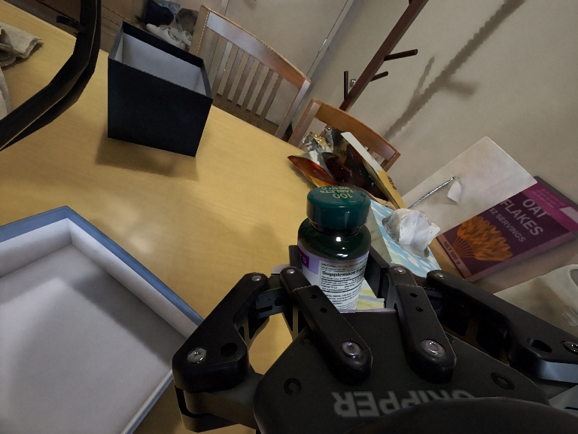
Q1. Estimate the camera's range to the snack bag @ (366, 175).
Options: 196.0 cm | 100.3 cm | 51.4 cm
A1. 51.4 cm

Q2. Determine whether the black box @ (174, 101) is positioned at a distance of less than 59 cm from the camera.
Options: Yes | No
A2. Yes

Q3. Let me know the depth of the paper towel roll @ (500, 181).
Options: 21.2 cm | 9.9 cm | 45.8 cm
A3. 45.8 cm

Q4. 60 cm: is the chair @ (293, 76) farther than that from the camera?
Options: Yes | No
A4. Yes

